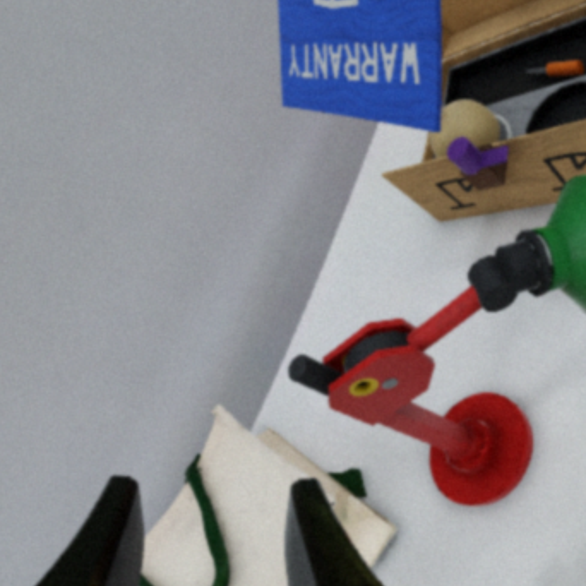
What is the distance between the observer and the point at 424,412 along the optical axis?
13.59 inches

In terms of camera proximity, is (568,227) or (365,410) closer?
(568,227)

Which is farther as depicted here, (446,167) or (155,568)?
(155,568)

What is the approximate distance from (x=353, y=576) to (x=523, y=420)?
0.323 meters

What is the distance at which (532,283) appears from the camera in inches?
9.82

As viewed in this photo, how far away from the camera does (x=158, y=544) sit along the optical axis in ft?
1.768

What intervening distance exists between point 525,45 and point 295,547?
0.538m

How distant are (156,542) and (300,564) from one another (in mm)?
512

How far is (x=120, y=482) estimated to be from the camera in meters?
0.111

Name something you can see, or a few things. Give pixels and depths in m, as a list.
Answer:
- lamp stem (364, 374): 0.278 m
- card (374, 64): 0.236 m

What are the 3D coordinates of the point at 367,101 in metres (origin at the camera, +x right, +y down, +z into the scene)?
(0.037, -0.090, 0.248)

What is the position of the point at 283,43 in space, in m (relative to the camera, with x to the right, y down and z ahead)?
(-0.003, -0.147, 0.299)

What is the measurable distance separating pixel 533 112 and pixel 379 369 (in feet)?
1.027

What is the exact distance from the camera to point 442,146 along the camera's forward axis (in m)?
0.461

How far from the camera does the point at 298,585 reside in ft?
0.340

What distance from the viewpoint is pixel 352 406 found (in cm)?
29.8

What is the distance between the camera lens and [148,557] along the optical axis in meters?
0.533

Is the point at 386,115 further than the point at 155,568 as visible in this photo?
No
